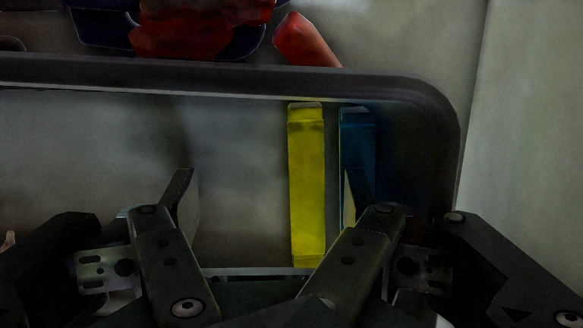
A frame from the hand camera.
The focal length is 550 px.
In the picture from the camera on the wrist, what's the up/down difference between the spot at pixel (x=338, y=15) and the gripper's direction line, in cm?
=> 6.2 cm up
In the picture from the camera on the wrist, what's the up/down difference between the spot at pixel (x=474, y=77) and the gripper's direction line, in cm?
=> 4.0 cm up
In the picture from the camera on the wrist, what's the up/down difference between the spot at pixel (x=24, y=34) and the gripper's direction line, in cm?
=> 5.6 cm up
What distance separates the spot at pixel (x=24, y=34) from the camera, in cm?
=> 20.3 cm
Quick one: lateral offset from the jaws to the spot at pixel (x=474, y=77), in cm?
=> 7.6 cm to the right
